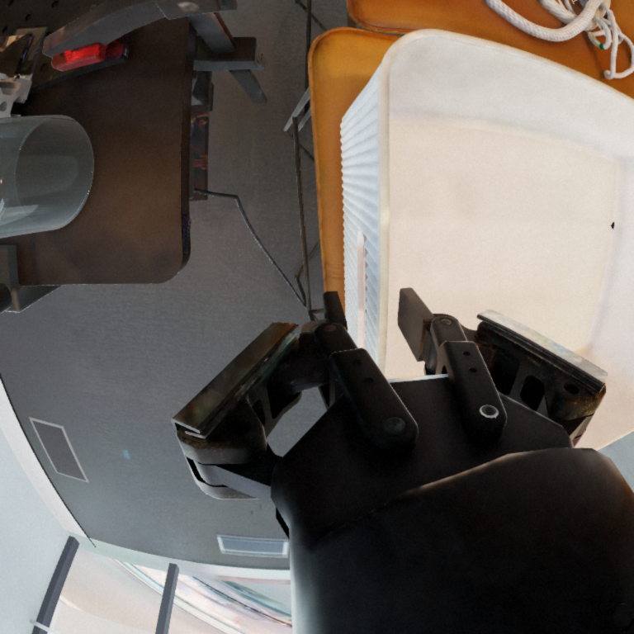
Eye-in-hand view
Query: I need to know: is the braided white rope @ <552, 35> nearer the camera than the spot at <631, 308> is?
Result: yep
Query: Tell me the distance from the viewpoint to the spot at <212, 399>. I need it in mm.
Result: 82 mm
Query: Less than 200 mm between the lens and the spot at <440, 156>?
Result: nope
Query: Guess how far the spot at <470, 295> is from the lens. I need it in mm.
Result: 312 mm
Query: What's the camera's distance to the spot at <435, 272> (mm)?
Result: 298 mm
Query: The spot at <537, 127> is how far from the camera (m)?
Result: 0.224 m
